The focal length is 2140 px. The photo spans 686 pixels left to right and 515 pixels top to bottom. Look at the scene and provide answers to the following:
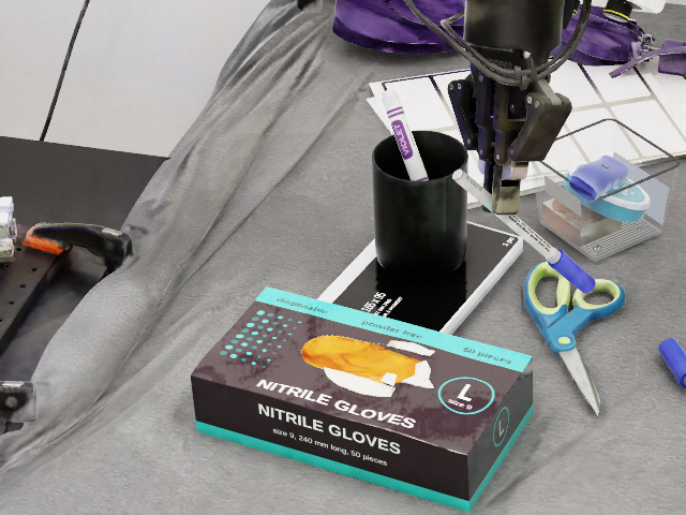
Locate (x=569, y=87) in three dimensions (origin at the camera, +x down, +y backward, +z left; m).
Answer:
(-0.170, -2.142, -0.226)

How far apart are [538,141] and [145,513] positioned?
0.414m

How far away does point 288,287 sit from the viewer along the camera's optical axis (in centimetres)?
188.7

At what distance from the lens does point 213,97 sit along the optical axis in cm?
217.1

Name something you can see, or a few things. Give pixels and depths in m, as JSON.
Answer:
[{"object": "marker", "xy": [540, 244], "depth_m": 1.670}, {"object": "glove box", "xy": [324, 369], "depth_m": 1.691}]

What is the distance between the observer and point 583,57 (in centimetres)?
217.6

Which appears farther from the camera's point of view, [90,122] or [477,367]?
[90,122]

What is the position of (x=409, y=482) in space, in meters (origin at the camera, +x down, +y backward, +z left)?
(0.173, -1.649, -0.052)

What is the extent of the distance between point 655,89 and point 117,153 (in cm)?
53.7

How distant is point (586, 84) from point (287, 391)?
24.38 inches

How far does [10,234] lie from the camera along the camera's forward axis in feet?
6.254

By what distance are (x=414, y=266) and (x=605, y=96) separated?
15.09 inches

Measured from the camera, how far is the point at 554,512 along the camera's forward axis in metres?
1.636

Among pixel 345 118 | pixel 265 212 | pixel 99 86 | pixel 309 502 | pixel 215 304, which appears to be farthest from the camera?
pixel 99 86

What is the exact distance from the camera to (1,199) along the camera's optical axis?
1.912 meters

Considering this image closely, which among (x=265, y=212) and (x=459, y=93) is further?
(x=265, y=212)

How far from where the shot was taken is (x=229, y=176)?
202.4 cm

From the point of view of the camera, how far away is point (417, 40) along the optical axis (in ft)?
7.135
